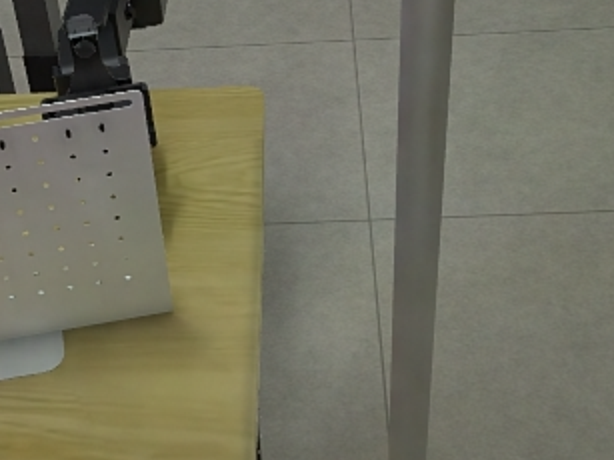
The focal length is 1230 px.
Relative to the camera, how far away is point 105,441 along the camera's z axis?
3.346 feet

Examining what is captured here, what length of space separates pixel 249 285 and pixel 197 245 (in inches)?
3.05

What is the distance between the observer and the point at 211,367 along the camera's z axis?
3.537ft

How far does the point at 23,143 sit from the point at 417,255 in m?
0.448

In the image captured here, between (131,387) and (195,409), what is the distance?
2.49 inches

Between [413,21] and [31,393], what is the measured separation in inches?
26.05

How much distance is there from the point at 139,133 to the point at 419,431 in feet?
1.261

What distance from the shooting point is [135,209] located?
1.021 m

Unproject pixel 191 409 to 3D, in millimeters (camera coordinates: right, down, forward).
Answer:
(-99, 153, 1043)

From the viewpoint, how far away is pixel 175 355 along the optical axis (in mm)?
1089

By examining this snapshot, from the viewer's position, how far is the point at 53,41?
1.694 metres

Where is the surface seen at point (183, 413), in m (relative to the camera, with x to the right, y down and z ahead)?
(-0.106, 0.156, 1.040)

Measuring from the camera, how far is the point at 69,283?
1.070 meters

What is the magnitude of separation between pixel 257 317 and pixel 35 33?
0.742m

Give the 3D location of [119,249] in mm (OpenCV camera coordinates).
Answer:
(-163, 16, 1052)

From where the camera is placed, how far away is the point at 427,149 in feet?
1.809

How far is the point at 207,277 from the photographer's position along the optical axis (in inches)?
45.73

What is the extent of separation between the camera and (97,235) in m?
1.034
